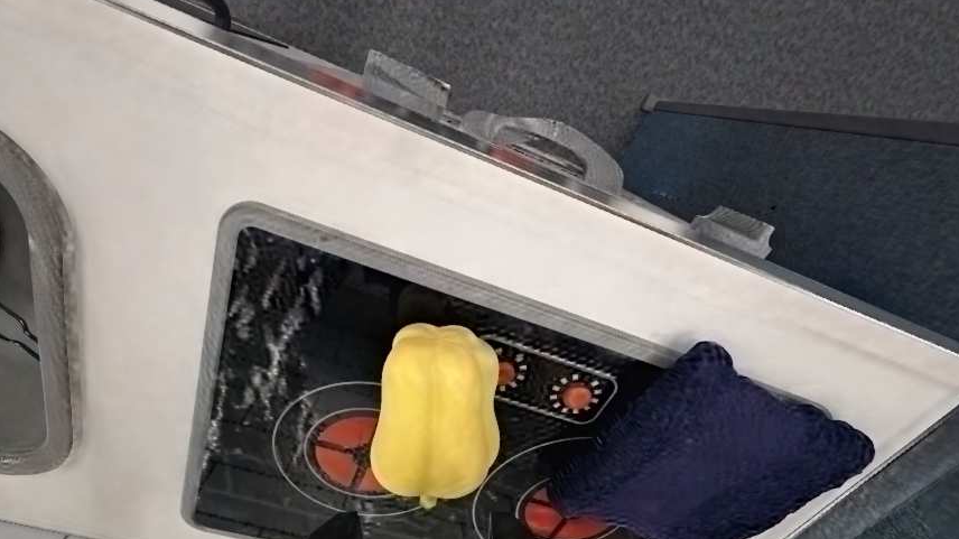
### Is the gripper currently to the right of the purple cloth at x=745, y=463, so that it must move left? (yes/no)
no

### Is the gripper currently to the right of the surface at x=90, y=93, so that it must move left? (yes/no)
yes

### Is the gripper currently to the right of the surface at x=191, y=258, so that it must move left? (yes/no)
yes

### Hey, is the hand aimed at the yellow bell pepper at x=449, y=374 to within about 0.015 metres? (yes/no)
no

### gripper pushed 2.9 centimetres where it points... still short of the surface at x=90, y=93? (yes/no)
yes

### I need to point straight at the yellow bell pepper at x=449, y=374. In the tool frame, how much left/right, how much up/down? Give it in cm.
0.7 centimetres to the right, 3.1 centimetres up

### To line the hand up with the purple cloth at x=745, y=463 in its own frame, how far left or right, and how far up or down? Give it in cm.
13.0 centimetres to the right, 2.6 centimetres down

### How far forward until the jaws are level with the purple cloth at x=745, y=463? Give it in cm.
4.6 centimetres

